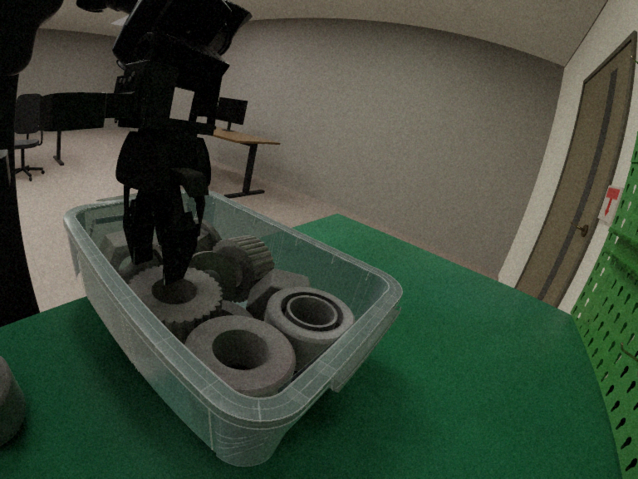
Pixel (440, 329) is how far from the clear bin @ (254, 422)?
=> 0.465 metres
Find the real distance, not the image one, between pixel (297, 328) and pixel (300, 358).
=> 0.033 metres
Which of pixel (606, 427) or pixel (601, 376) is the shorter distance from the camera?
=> pixel (606, 427)
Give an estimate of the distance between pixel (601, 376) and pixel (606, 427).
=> 0.152 metres
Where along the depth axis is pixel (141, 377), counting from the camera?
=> 0.290 metres
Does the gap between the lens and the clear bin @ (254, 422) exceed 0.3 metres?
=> no
